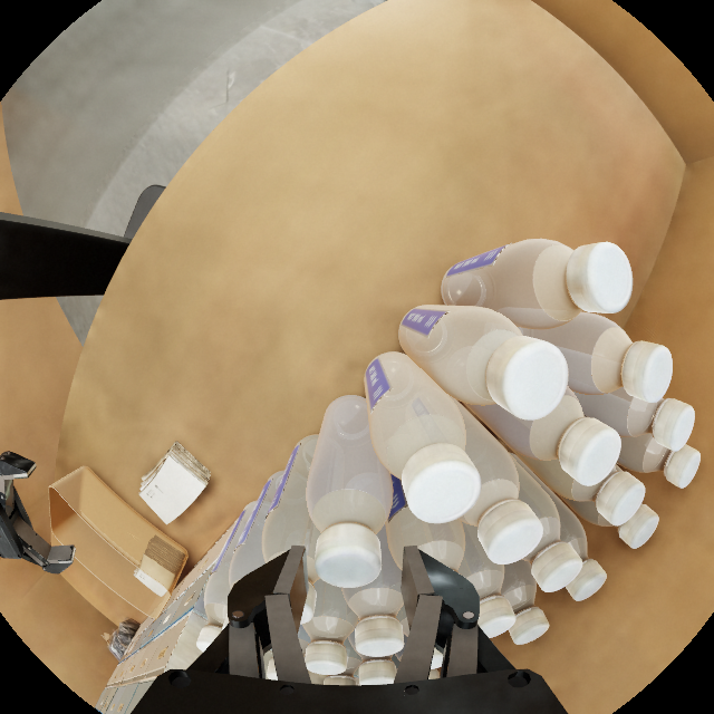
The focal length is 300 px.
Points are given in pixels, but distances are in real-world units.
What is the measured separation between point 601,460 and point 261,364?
29.9cm

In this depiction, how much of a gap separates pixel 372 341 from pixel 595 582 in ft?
0.983

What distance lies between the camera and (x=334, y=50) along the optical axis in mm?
238

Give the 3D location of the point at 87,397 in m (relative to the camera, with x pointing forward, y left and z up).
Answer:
(0.313, 0.391, -0.059)

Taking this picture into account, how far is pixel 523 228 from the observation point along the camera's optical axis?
282 mm

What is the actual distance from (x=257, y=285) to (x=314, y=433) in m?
0.169

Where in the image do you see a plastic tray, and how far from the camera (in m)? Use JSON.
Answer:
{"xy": [94, 528], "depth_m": 0.257}

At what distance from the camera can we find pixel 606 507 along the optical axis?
0.405ft

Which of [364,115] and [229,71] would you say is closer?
[364,115]

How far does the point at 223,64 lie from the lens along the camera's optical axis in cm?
88.0

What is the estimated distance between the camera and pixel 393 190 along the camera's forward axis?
0.276 m

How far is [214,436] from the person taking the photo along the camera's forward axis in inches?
12.64

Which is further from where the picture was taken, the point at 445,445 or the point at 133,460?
the point at 133,460

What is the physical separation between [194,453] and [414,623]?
342 millimetres

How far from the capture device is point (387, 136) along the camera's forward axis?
264mm

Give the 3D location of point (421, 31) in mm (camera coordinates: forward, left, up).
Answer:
(229, -86, 438)

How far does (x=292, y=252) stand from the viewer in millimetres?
287

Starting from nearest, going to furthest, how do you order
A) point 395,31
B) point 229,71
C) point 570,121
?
point 395,31, point 570,121, point 229,71
